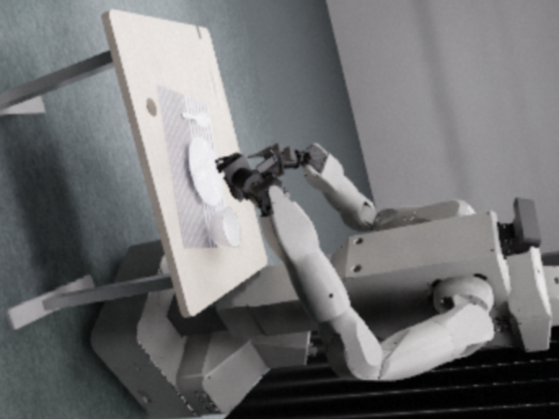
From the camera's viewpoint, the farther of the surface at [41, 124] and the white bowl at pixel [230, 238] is the surface at [41, 124].
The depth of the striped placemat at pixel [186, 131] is 186 cm.
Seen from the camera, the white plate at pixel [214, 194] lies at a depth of 192 cm.
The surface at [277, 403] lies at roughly 262 cm from the camera.
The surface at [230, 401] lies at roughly 230 cm from the camera.
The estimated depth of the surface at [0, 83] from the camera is 207 cm.
